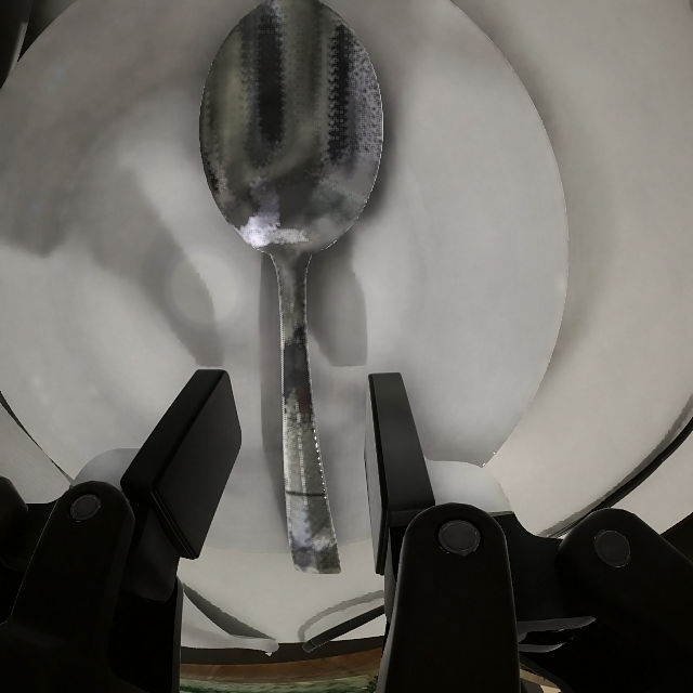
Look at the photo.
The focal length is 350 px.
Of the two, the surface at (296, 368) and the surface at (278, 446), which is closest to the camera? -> The surface at (296, 368)
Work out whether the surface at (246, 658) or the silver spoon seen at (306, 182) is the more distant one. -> The surface at (246, 658)
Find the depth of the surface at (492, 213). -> 6.4 cm
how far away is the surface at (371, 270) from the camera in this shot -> 8.0 cm
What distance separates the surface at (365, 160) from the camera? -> 6.3 cm
